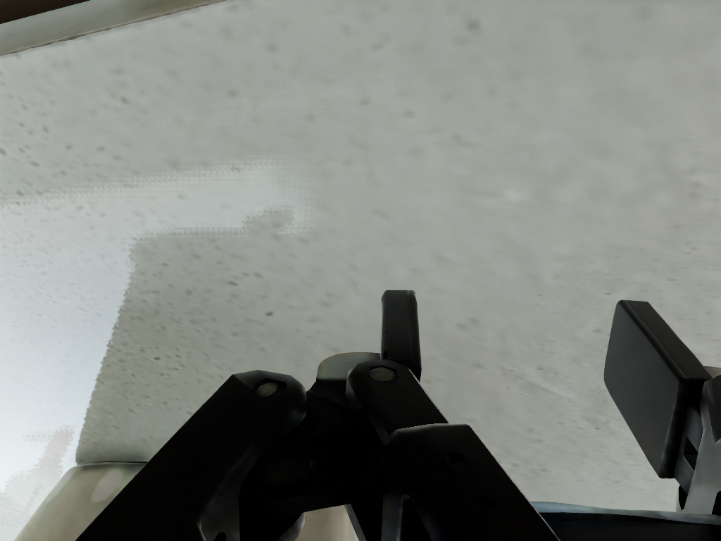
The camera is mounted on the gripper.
the spot at pixel (612, 375) distance to camera - 0.166 m.
closer one (the spot at pixel (77, 88), the spot at pixel (409, 359)) - The spot at pixel (409, 359).
excess range of the spot at pixel (46, 394) relative to the spot at pixel (340, 269) - 0.120 m.
